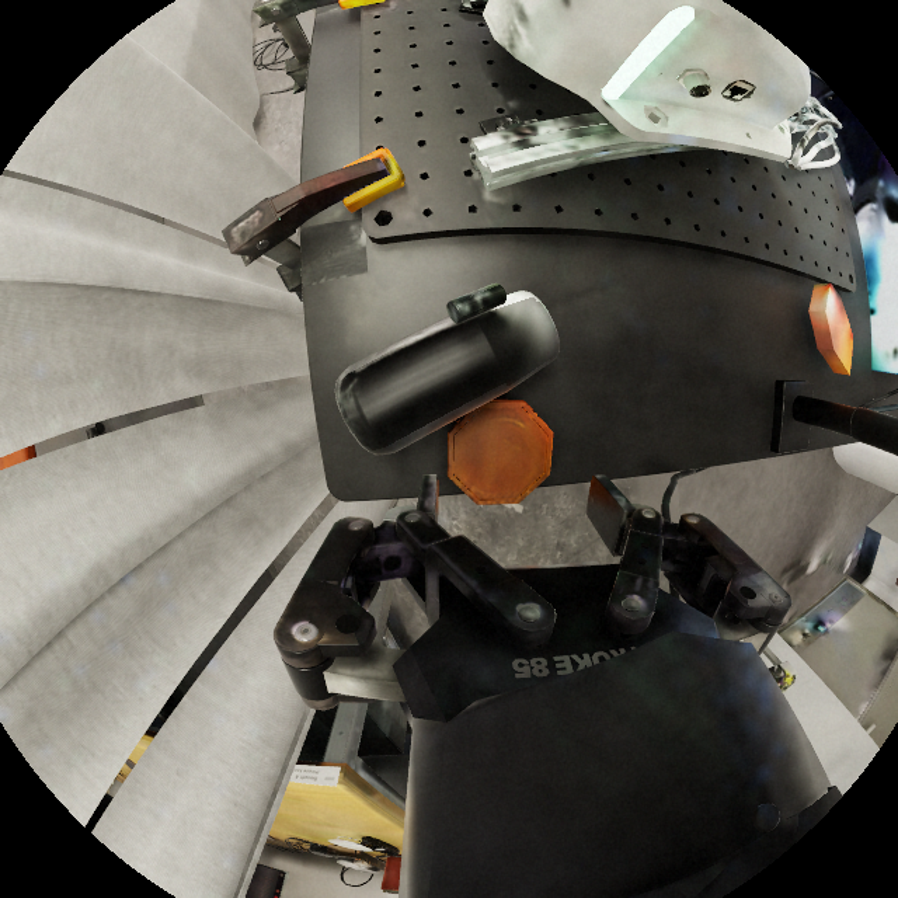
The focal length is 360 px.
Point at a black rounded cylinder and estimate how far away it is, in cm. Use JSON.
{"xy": [420, 373], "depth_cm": 16.0}
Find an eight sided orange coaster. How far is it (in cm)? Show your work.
Position in the image: (508, 466)
Opposite edges: (447, 452), (551, 452)
Apparent size = 551 − 447 = 104 px
Actual size ≈ 6.2 cm
Depth = focal length × actual size ÷ apparent size = 360 × 6.2 ÷ 104 = 21.5 cm
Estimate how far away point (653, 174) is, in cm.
16.1
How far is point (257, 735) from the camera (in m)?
0.259
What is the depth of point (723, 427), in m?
0.215
